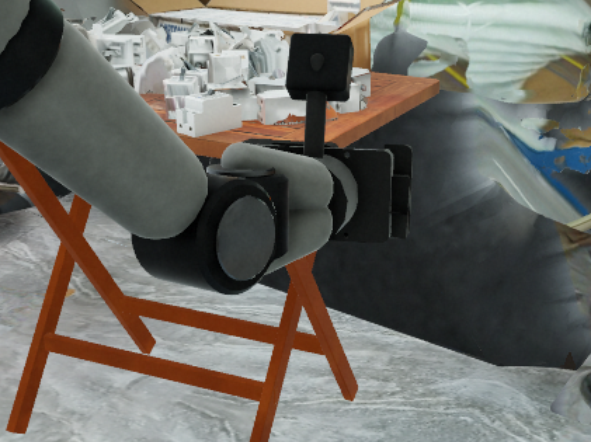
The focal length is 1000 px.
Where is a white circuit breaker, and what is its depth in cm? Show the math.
Pixel: (218, 105)
Endpoints: (177, 118), (239, 105)
Size in the image = sqrt((239 - 177)^2 + (118 - 105)^2) = 63 px
Real size: about 7.5 cm
Distance from the camera = focal length * real size / size in the image = 1000 * 7.5 / 63 = 119.0 cm
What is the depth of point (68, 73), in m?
0.43
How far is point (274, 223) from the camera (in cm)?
56.3
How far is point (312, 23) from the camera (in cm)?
141.2
